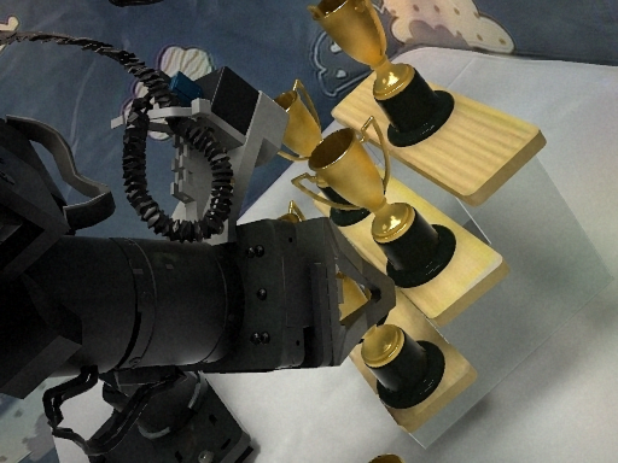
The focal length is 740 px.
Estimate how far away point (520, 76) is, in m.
0.701
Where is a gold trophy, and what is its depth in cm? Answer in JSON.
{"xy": [338, 164], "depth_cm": 39.2}
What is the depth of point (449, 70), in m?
0.793
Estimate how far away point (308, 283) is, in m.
0.329
